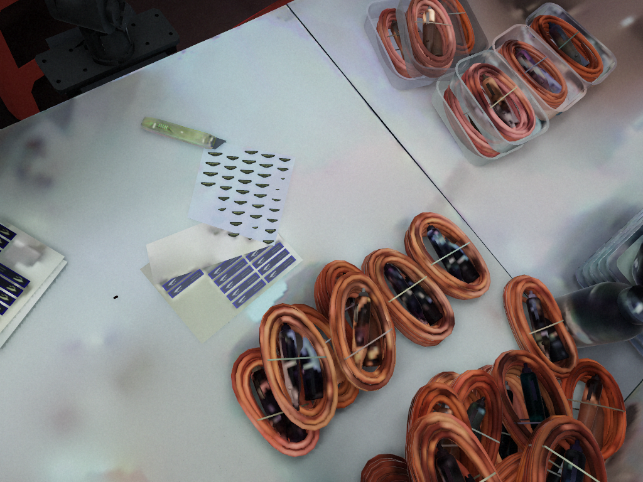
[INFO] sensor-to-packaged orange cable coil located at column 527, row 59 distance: 76.6cm
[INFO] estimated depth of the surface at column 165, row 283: 61.3cm
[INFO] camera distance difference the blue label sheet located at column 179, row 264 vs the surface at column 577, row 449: 13.1cm
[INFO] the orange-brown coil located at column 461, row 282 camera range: 64.6cm
